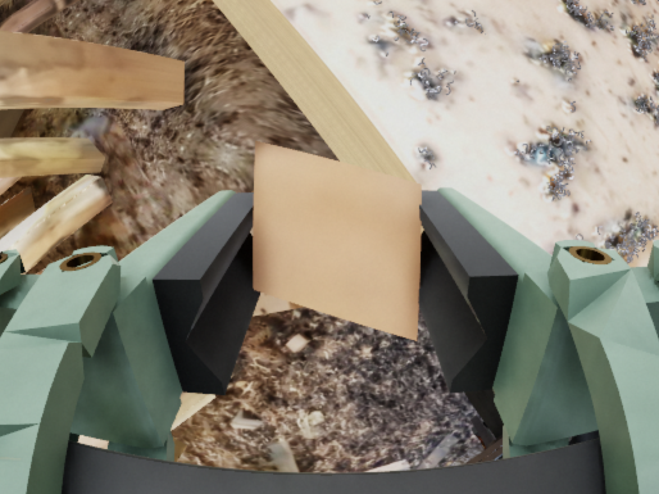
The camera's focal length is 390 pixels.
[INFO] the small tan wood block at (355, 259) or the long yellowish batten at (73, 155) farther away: The long yellowish batten
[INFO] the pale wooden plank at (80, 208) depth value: 50.7 centimeters
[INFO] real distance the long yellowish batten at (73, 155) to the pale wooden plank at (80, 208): 8.2 centimeters
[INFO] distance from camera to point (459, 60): 13.9 centimeters
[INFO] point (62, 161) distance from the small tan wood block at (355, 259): 57.9 centimeters
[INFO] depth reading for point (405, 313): 8.6 centimeters
